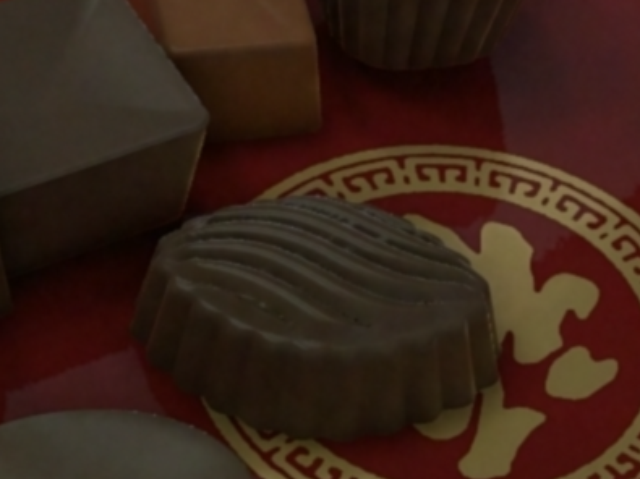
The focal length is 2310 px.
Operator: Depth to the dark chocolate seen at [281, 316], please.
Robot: 8.9 in
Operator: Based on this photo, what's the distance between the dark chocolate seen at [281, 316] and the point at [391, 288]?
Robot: 0.4 in
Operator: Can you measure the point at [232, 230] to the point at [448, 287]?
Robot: 0.9 in
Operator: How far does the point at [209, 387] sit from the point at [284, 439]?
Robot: 0.4 in
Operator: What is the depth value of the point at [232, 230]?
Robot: 9.1 in
